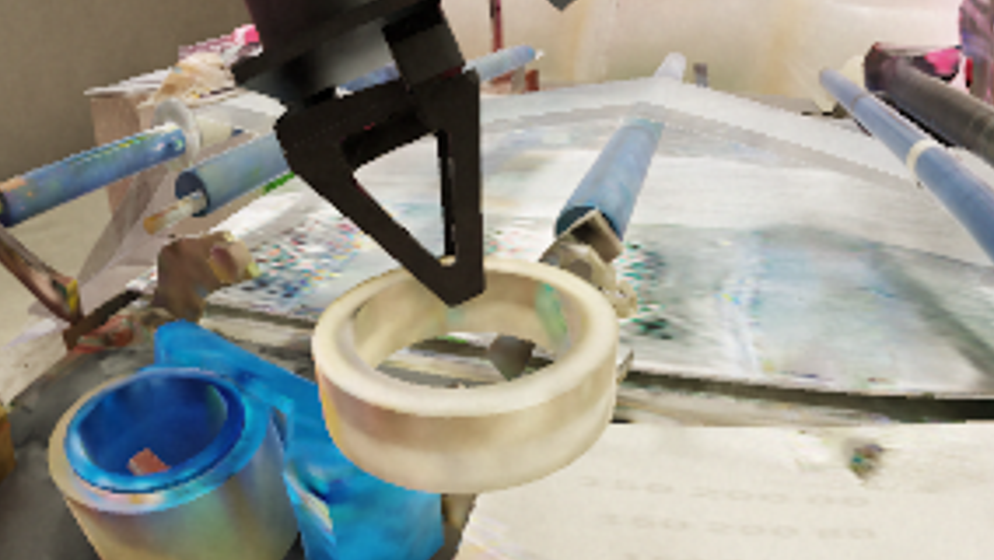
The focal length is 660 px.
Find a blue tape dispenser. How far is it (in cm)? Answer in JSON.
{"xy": [211, 488], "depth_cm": 20.5}
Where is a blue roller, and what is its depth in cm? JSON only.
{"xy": [260, 162], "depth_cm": 44.6}
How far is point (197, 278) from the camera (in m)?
0.38
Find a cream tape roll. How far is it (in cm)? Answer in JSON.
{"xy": [372, 320], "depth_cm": 21.8}
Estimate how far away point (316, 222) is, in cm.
55.4
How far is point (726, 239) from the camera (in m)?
0.54
